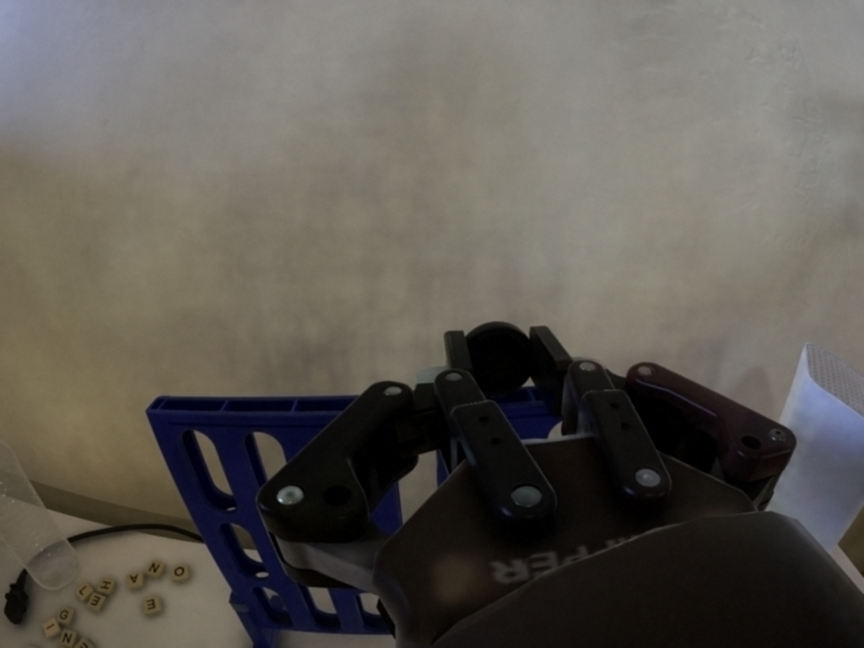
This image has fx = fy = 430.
Tell me how much farther the gripper must advance to line up with the clear plastic water bottle located at (18, 495).
2.8 cm
For the next grasp on the clear plastic water bottle located at (18, 495), shift left or shift right?
left
